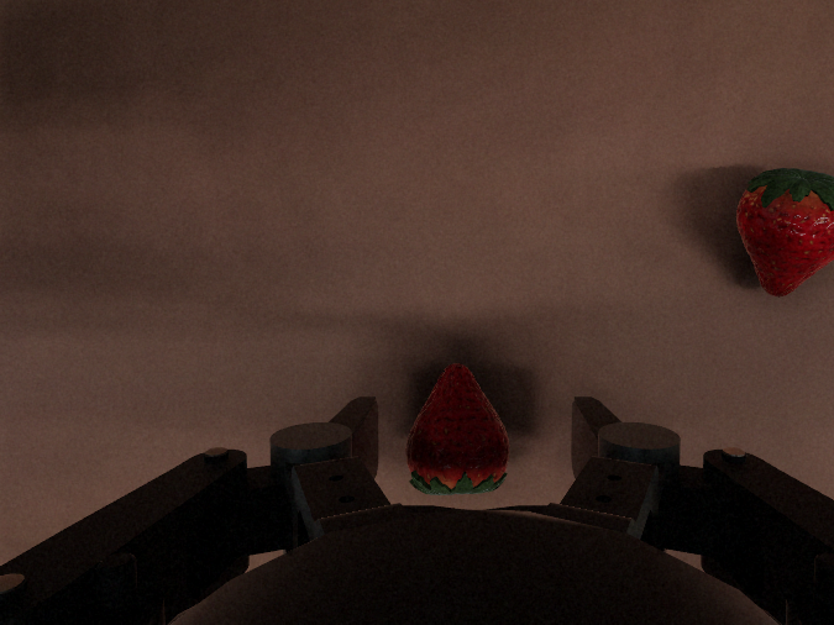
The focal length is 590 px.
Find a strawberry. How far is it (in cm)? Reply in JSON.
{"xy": [459, 460], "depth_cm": 16.2}
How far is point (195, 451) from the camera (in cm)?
19.5
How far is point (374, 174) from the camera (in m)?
0.191
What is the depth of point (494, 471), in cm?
16.6
